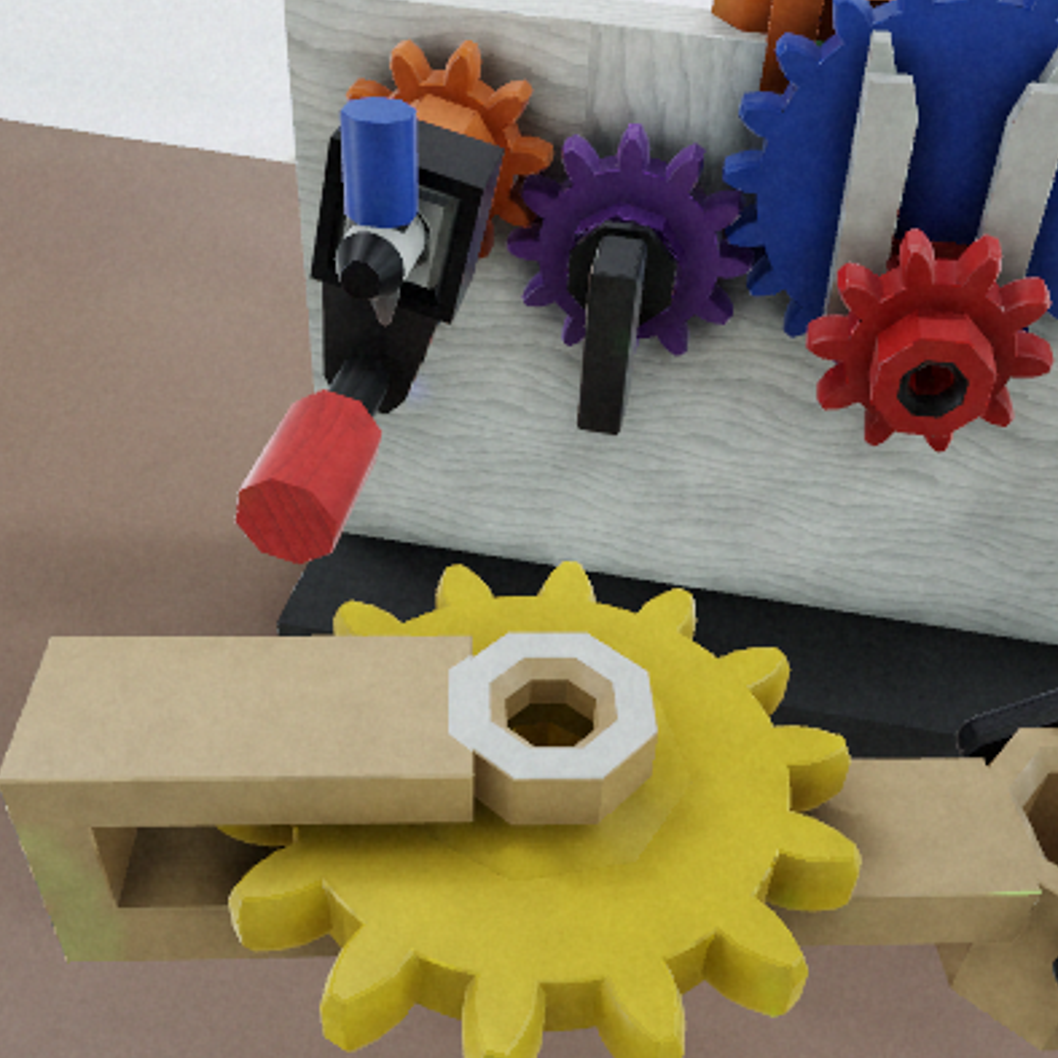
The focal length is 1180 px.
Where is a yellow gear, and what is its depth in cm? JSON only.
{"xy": [530, 906], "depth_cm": 12.6}
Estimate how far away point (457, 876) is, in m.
0.13
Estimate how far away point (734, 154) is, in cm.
30.5
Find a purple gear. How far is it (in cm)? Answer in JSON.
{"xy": [656, 186], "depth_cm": 30.5}
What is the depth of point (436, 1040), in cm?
29.8
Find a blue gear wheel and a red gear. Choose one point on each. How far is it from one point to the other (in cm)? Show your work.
Blue gear wheel: at (941, 65), depth ≈ 27.5 cm
Red gear: at (941, 334), depth ≈ 26.5 cm
Gap in the image plane ≈ 6.5 cm
Depth gap = 27.5 - 26.5 = 1.0 cm
Total distance = sqrt(gap in the image plane^2 + depth gap^2) = sqrt(6.5^2 + 1.0^2) = 6.6 cm
